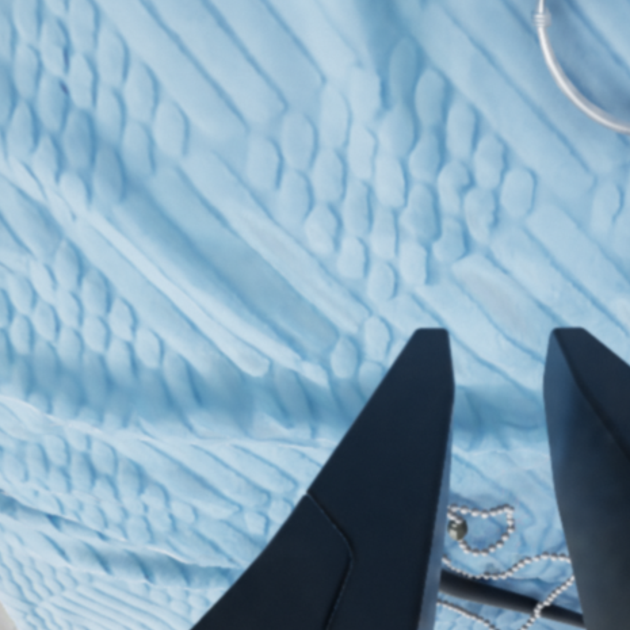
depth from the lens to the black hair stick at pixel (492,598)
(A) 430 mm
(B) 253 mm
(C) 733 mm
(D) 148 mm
B
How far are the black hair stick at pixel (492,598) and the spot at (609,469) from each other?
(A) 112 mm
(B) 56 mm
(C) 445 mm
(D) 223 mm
D
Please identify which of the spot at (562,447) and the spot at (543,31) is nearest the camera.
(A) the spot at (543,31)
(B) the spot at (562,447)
B
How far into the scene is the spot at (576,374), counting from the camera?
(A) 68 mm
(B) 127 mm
A
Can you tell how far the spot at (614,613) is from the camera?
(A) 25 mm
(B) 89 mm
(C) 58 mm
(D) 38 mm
C
